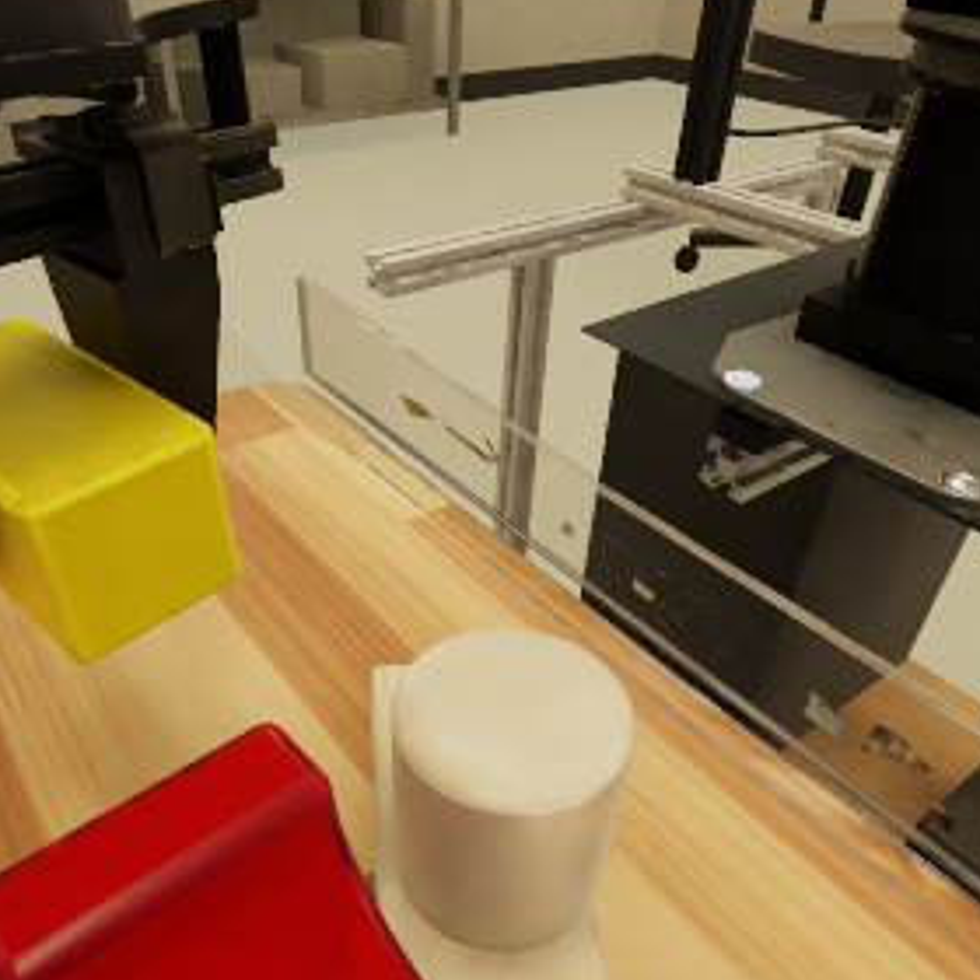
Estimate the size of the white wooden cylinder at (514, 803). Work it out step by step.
Real size ~ 3.9 cm
Opposite edges: (514, 630), (514, 951)
Size in the image = 951 - 630 = 321 px
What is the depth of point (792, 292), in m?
0.340
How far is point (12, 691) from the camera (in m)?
0.202
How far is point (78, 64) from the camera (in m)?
0.084
